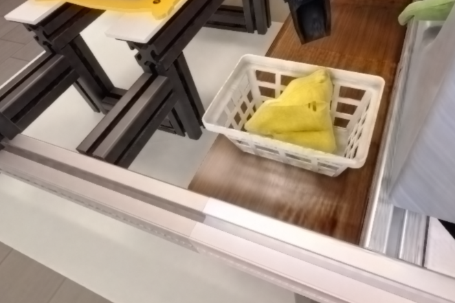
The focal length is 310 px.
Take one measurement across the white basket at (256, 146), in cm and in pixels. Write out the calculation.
Physical span: about 14.8 cm
Opposite edges: (218, 92), (373, 130)
Apparent span = sqrt((373 - 218)^2 + (130 - 92)^2) = 160 px
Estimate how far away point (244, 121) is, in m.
0.333
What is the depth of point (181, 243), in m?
0.264
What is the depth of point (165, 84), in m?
0.362
